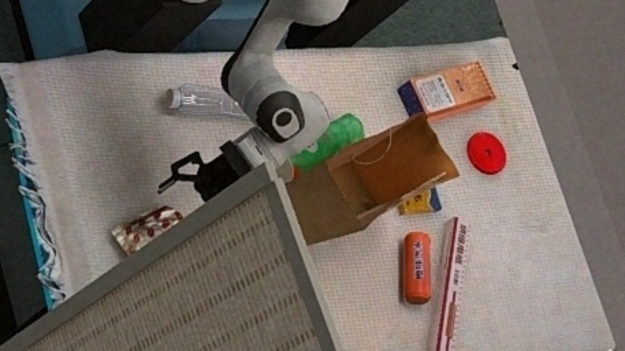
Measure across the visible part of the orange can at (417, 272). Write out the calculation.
Physical size ≈ 14.4 cm
Edge pixels: (417, 232), (417, 304)
Size in pixels = 304 - 232 = 72 px
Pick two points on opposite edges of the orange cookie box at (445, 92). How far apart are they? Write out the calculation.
Physical size ≈ 9.9 cm
Edge pixels: (439, 71), (453, 116)
Size in pixels = √((453 - 439)² + (116 - 71)²) = 47 px
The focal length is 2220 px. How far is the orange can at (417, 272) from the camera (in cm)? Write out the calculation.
Distance from the camera = focal length × physical size / size in pixels = 2220 × 14.4 / 72 = 444.0 cm
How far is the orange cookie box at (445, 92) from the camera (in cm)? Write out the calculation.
Distance from the camera = focal length × physical size / size in pixels = 2220 × 9.9 / 47 = 467.6 cm
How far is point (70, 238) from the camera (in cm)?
413.5
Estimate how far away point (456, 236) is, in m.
4.500
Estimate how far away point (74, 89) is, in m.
4.279
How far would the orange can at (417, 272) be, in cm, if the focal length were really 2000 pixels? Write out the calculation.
Distance from the camera = focal length × physical size / size in pixels = 2000 × 14.4 / 72 = 400.0 cm
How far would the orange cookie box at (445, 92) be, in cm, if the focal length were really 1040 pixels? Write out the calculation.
Distance from the camera = focal length × physical size / size in pixels = 1040 × 9.9 / 47 = 219.1 cm
